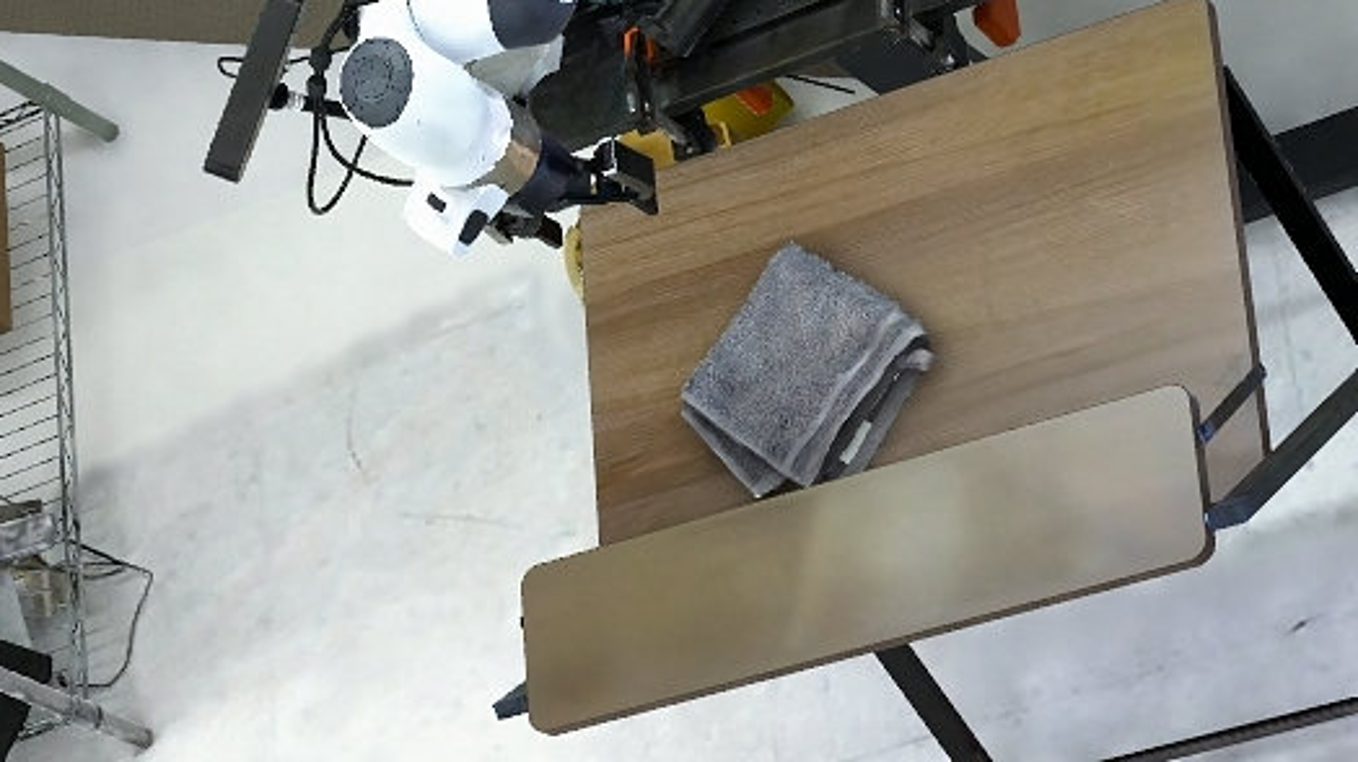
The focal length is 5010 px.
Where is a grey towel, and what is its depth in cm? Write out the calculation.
Pixel: (796, 374)
Edge pixels: (738, 479), (871, 288)
Apparent size = √((871 − 738)² + (479 − 288)²) = 233 px
Actual size ≈ 20.0 cm
Distance from the camera = focal length × actual size ÷ apparent size = 5010 × 20.0 ÷ 233 = 430.0 cm
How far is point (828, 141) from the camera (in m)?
4.358
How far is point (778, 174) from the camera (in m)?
4.377
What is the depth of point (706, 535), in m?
4.130
